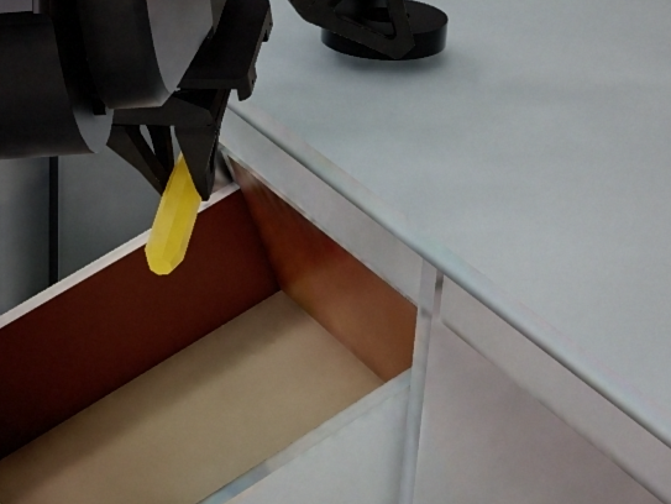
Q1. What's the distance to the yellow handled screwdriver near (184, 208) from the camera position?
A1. Approximately 83.2 cm.

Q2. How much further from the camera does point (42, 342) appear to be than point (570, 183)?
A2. Point (42, 342) sits 27.2 cm further back.

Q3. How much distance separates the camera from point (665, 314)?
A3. Its depth is about 76.0 cm.

